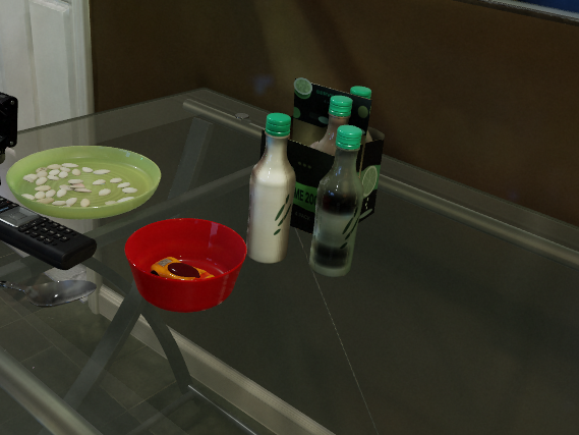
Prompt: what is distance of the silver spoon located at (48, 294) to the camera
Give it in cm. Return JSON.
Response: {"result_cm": 63.5}

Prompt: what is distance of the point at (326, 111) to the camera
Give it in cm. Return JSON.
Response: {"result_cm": 78.0}

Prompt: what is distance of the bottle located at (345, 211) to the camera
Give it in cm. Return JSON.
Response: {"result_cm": 66.9}

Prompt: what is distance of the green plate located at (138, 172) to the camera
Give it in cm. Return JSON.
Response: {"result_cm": 88.5}

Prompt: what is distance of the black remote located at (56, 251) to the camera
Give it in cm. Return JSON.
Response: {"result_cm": 66.4}

